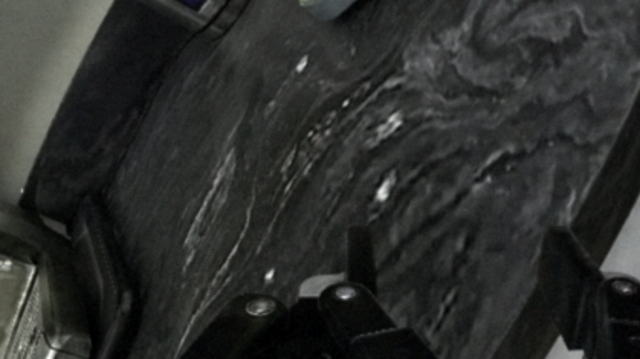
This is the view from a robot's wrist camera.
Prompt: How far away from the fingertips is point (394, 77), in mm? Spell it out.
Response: One hundred sixty-two millimetres.

